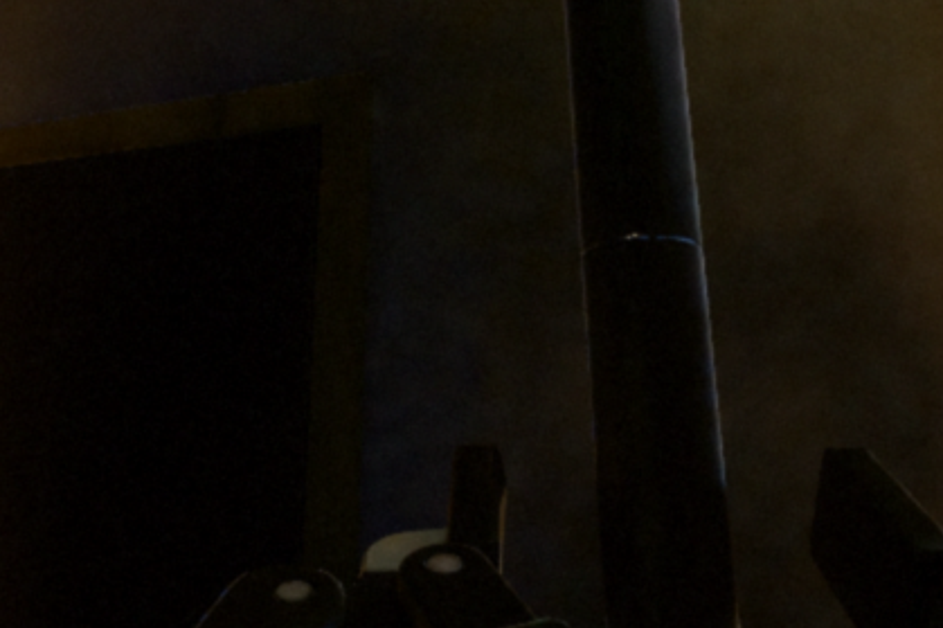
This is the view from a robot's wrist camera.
> Do you know how far the fingertips are from the spot at pixel (856, 311)?
The gap between the jaw tips and the spot at pixel (856, 311) is about 18.8 cm.
